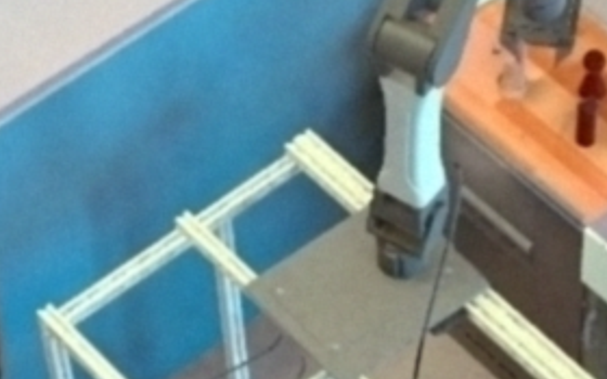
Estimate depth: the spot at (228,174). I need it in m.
Approximately 3.49 metres
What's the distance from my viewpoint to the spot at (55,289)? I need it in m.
Approximately 3.37 metres
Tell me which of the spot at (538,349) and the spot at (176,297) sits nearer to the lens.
The spot at (538,349)
